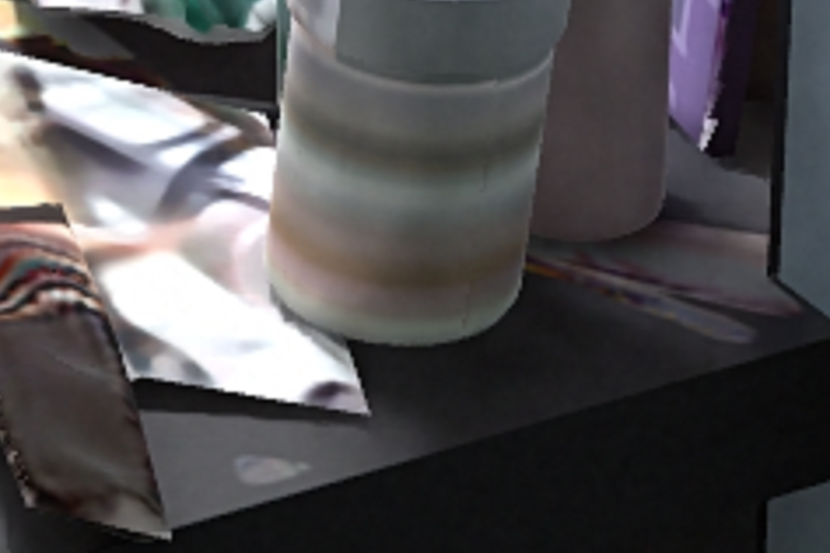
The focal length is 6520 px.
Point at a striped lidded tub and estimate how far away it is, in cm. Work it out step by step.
Location: (362, 250)
Opposite edges: (283, 85), (542, 122)
Size in the image = sqrt((542 - 283)**2 + (122 - 85)**2) = 262 px
Real size ~ 6.0 cm
Depth = focal length * real size / size in the image = 6520 * 6.0 / 262 = 149.3 cm
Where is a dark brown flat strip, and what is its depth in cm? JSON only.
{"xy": [57, 407], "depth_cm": 144.4}
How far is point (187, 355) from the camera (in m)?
1.48
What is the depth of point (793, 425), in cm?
151.3
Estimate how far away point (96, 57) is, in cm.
162.5
